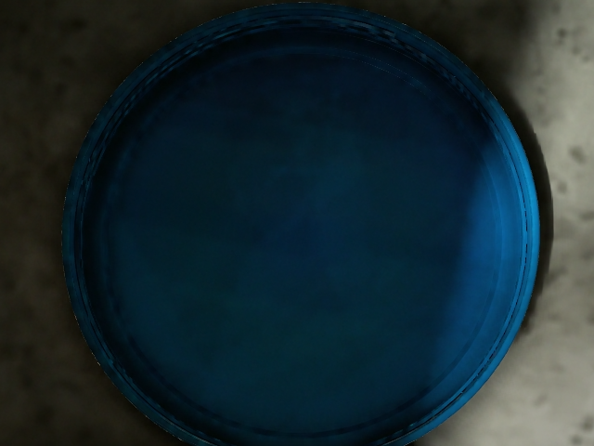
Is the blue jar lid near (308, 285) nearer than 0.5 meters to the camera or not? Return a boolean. True
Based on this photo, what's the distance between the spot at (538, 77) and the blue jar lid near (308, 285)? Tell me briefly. Roughly 0.066 meters in a straight line.
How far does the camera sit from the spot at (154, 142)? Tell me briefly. I'd estimate 0.312 meters.
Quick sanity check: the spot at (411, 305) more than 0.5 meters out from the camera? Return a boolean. False
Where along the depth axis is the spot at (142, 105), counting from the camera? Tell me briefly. The camera is 0.312 meters from the spot at (142, 105).
